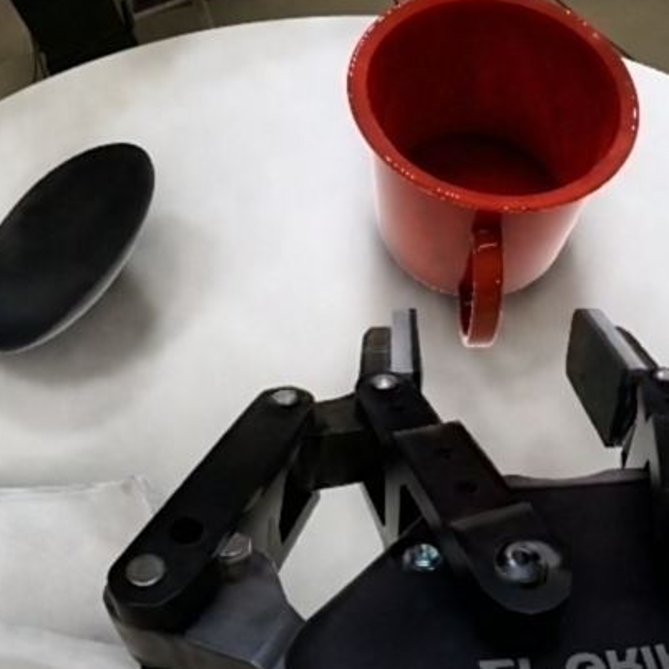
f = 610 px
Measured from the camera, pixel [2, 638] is 144mm away.
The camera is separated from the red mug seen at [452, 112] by 239mm.
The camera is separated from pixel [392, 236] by 222mm.
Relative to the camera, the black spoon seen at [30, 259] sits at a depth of 250mm.
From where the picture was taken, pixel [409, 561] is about 81mm away.
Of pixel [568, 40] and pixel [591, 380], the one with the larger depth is pixel [568, 40].
